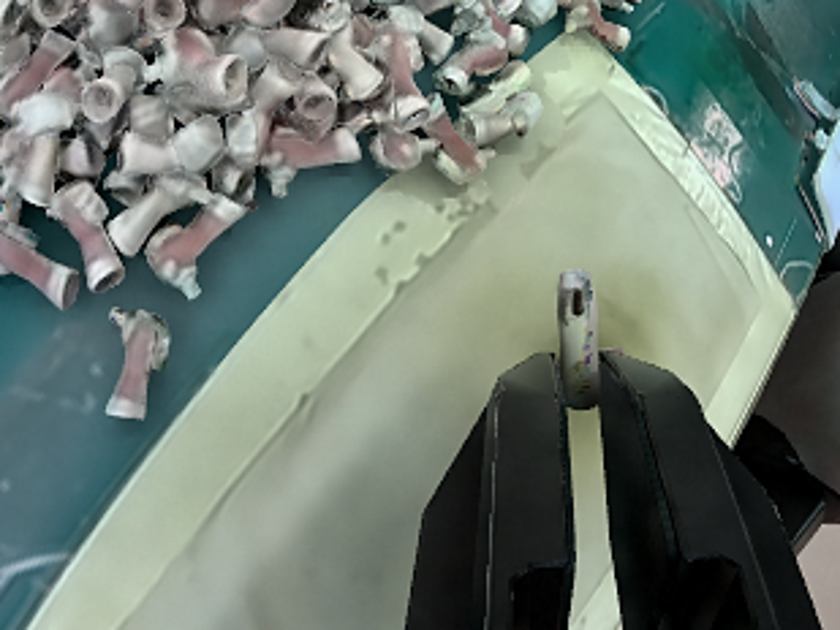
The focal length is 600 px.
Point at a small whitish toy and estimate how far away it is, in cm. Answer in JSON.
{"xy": [585, 308], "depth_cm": 9.2}
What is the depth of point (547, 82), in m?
0.17
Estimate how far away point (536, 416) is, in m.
0.07
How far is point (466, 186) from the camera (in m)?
0.15
